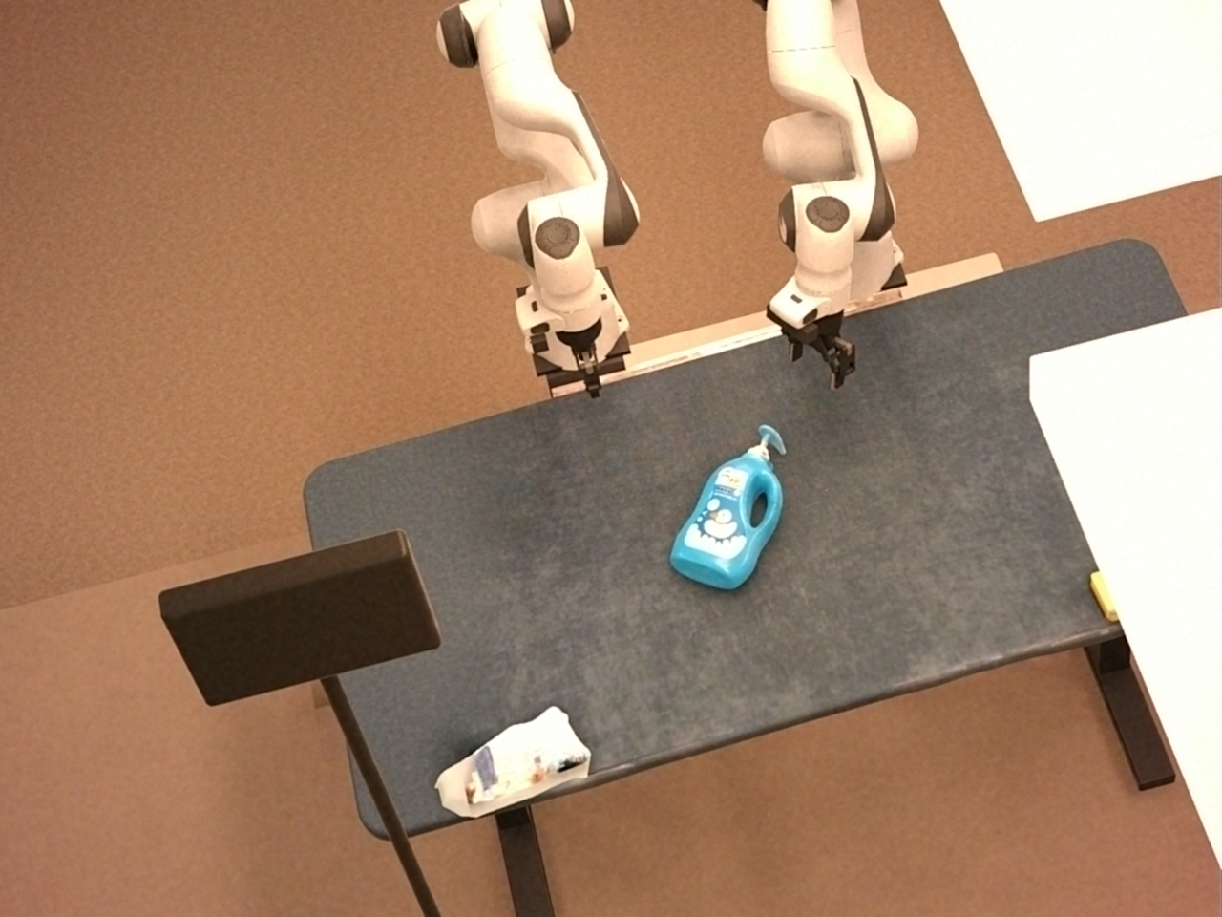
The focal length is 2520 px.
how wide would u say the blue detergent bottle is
0.13 m
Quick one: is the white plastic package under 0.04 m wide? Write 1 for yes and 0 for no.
0
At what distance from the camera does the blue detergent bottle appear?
4.05 m
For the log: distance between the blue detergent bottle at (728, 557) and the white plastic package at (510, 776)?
0.50 m
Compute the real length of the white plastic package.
0.23 m
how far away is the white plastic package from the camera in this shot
3.91 m
